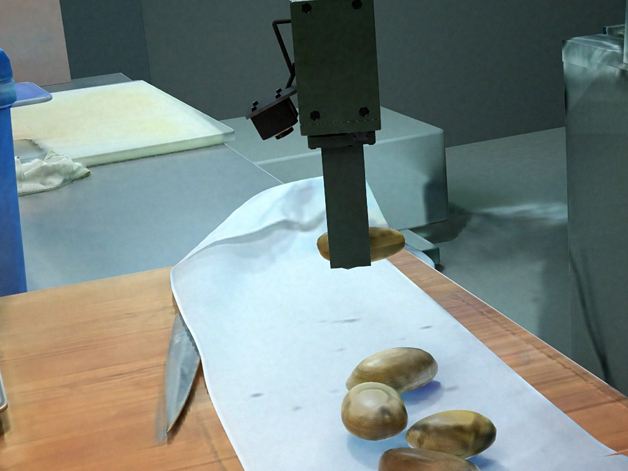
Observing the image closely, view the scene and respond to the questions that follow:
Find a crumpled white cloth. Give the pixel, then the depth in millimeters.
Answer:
(42, 179), 1543 millimeters

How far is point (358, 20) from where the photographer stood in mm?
592

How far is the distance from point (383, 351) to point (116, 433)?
179mm

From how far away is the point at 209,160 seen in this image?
1623 mm

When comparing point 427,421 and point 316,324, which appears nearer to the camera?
point 427,421

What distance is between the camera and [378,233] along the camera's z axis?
0.697 metres

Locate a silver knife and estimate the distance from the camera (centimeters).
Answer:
(184, 342), 85.6 centimeters

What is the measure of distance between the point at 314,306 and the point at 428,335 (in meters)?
0.114

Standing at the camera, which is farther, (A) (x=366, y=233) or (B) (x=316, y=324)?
(B) (x=316, y=324)

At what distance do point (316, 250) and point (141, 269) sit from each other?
218mm

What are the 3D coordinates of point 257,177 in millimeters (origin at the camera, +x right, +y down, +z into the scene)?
(-73, -76, 1507)

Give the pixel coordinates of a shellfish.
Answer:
(371, 415)

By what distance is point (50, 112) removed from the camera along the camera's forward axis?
2.003 m

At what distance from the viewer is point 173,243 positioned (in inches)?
49.55

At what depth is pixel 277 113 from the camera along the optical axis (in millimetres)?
673

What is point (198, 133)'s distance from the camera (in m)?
1.720

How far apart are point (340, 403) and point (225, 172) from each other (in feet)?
2.714

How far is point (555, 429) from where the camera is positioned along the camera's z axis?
2.278ft

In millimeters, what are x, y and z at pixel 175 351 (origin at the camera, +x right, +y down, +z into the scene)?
(-100, 84, 842)

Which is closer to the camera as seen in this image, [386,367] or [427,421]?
[427,421]
